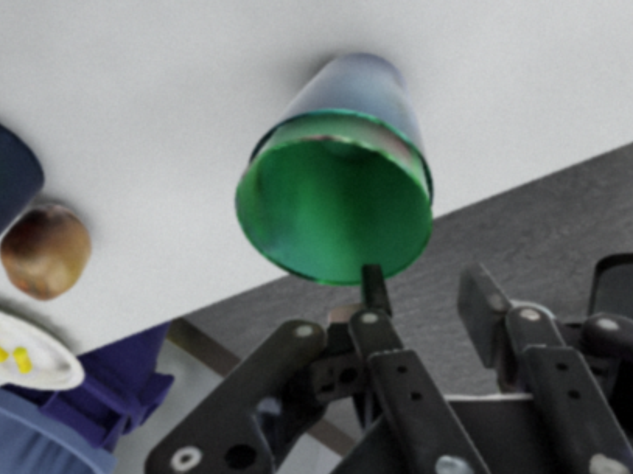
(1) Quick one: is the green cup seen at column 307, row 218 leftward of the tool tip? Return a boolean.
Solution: True
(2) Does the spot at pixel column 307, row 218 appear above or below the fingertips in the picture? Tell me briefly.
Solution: In the picture, the spot at pixel column 307, row 218 is above the fingertips.
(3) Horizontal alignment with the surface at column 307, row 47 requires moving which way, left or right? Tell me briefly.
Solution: Left.
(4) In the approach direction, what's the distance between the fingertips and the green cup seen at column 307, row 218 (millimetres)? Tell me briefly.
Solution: Around 63 mm to go.
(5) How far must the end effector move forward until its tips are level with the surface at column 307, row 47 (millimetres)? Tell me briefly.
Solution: About 101 mm.
